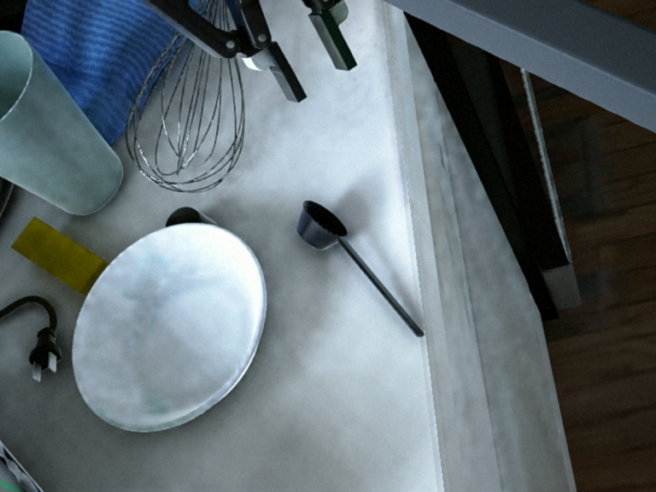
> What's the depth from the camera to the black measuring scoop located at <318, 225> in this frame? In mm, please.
562 millimeters
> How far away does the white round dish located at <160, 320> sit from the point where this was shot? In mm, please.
608 millimeters
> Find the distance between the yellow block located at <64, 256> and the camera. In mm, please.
635 millimeters
